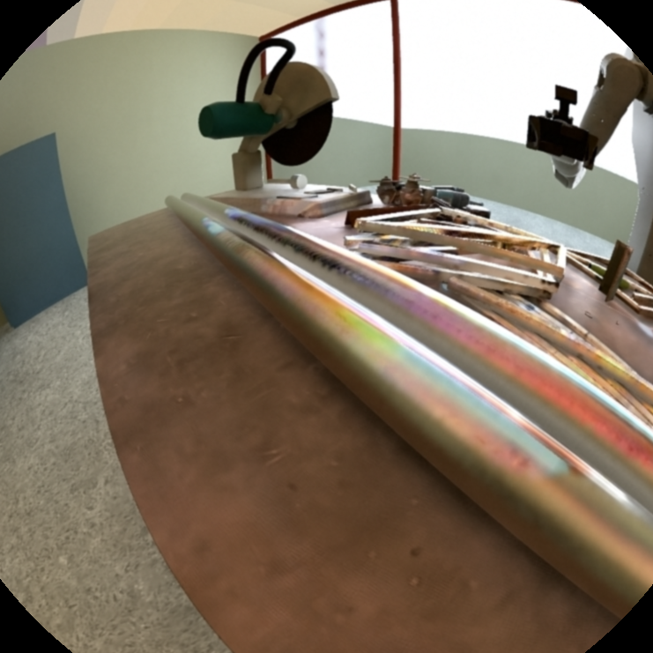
The distance from the spot at pixel (535, 285) to the long bar at (538, 328) is 70 millimetres.
The distance from the spot at pixel (254, 192) to the steel pipe at (586, 515) is 907 millimetres.
The distance from the spot at pixel (645, 385) to the spot at pixel (488, 422) is 210 millimetres.
The distance from the spot at pixel (406, 256) to the spot at pixel (374, 278) is 103 millimetres.
The steel pipe at (586, 515) appears at a camera distance of 62 millimetres.
Depth-wise, of the spot at pixel (254, 192) and the spot at pixel (550, 363), the nearer is the spot at pixel (550, 363).
The range from the camera to the long bar at (538, 328) is 215 millimetres.
The scene depth at the spot at pixel (488, 422) is 108 millimetres.
